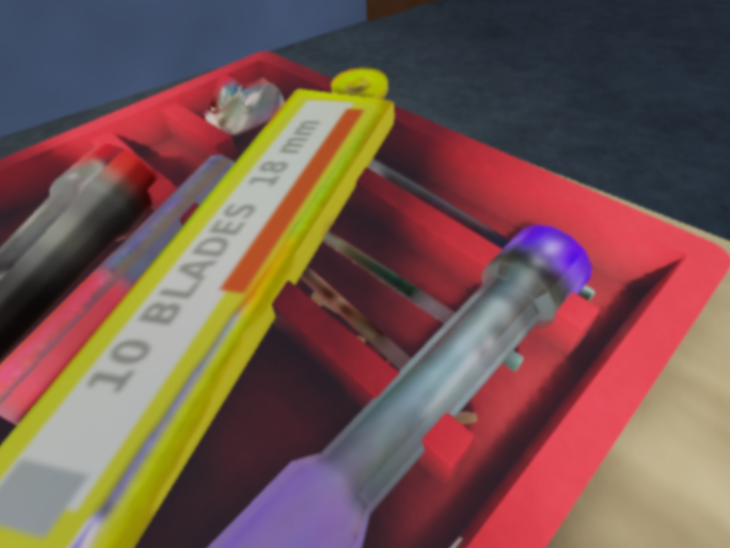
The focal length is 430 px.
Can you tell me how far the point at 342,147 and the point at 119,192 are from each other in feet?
0.174

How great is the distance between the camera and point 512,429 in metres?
0.074

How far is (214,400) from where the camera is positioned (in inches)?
2.83

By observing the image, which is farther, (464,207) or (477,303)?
(464,207)

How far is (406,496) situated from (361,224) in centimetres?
5.8

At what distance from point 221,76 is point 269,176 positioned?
60mm

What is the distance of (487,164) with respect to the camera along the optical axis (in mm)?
99

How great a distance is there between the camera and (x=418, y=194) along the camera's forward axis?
10.2 cm

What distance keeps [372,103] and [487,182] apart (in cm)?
3.6

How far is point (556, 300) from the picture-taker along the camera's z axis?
75 millimetres

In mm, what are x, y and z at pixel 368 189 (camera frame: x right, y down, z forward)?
(1, -20, 98)

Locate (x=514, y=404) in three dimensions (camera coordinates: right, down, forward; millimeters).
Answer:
(25, 21, 77)

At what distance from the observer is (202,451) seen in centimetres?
7.4

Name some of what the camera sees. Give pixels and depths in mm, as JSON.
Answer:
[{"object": "yellow blade case", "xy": [99, 464], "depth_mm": 64}]

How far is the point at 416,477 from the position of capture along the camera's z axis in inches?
2.78

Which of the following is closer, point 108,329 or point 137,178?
point 108,329

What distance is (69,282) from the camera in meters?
0.090
